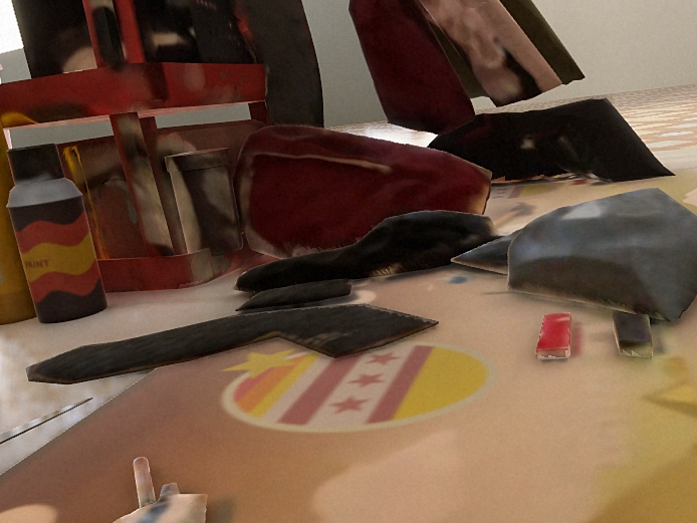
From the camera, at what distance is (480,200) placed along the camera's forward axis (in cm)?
80.4

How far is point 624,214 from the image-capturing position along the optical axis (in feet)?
1.673

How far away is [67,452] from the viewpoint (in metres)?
0.381

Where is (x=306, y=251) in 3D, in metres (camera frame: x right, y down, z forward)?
(-0.042, -0.010, 0.724)

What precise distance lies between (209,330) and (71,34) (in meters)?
0.426

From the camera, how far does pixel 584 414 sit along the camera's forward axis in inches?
12.98

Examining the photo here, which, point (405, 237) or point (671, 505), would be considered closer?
point (671, 505)

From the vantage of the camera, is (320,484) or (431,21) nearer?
(320,484)

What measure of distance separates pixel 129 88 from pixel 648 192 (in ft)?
1.579

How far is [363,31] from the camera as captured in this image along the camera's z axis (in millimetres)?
974

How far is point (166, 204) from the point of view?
766 mm

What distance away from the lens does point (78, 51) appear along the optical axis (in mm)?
795

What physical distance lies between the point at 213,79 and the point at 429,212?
27.9 centimetres

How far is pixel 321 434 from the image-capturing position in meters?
0.354

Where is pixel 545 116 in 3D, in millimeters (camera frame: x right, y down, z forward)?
(308, -225, 1083)

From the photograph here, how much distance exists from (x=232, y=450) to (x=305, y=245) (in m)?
0.385

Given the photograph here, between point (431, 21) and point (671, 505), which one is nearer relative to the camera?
point (671, 505)
